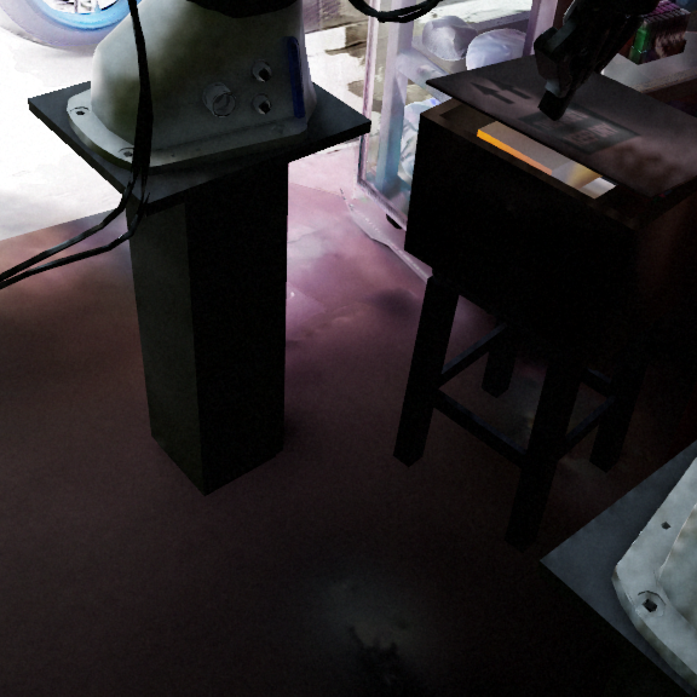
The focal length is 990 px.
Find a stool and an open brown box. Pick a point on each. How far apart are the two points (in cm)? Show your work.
Stool: at (565, 370), depth ≈ 95.1 cm
Open brown box: at (603, 280), depth ≈ 85.3 cm
Gap across the image ≈ 8.2 cm
Depth gap = 95.1 - 85.3 = 9.8 cm
Total distance = sqrt(gap across the image^2 + depth gap^2) = sqrt(8.2^2 + 9.8^2) = 12.8 cm
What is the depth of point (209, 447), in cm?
109.2
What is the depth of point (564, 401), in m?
0.97
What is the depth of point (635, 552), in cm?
55.7
